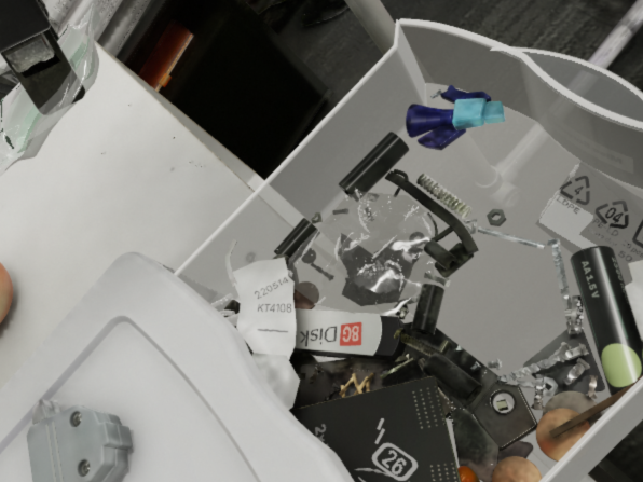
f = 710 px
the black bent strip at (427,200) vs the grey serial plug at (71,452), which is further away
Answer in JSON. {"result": "black bent strip"}
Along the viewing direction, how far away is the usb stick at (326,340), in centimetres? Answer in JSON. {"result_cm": 28.3}
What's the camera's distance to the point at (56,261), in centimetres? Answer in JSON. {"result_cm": 54.3}
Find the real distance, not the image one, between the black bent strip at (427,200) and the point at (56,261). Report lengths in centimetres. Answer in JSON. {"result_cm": 35.5}
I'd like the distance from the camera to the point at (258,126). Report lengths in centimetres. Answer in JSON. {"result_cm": 139.7}
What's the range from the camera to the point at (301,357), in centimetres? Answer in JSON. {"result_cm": 29.3}
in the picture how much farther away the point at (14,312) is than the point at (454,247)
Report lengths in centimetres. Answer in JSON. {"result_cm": 25.7}
